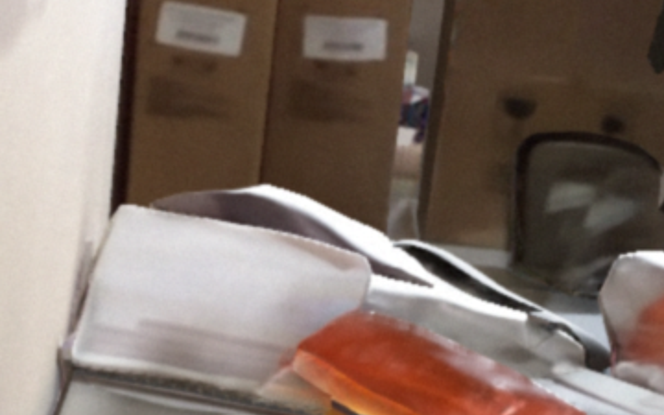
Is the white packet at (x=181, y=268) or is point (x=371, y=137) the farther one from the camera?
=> Point (x=371, y=137).
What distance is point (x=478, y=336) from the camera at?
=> 1.25m.
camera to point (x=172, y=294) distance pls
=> 1.23m.
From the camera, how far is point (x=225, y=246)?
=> 1.24m.
